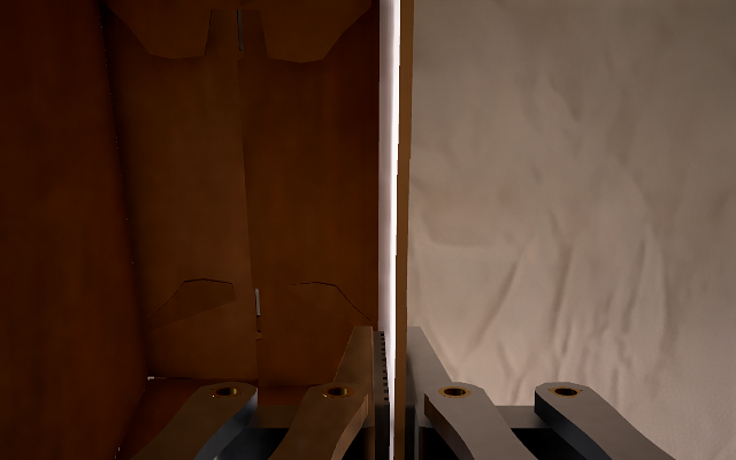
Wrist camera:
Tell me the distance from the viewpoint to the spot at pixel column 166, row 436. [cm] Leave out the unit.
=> 12.7
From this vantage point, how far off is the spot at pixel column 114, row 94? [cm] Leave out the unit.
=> 29.6
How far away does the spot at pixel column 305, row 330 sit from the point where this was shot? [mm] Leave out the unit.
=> 334
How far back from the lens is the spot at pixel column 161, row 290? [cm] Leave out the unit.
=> 32.8
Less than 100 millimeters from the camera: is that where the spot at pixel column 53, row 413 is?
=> No.
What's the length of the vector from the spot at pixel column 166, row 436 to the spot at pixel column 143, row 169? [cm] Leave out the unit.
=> 19.6
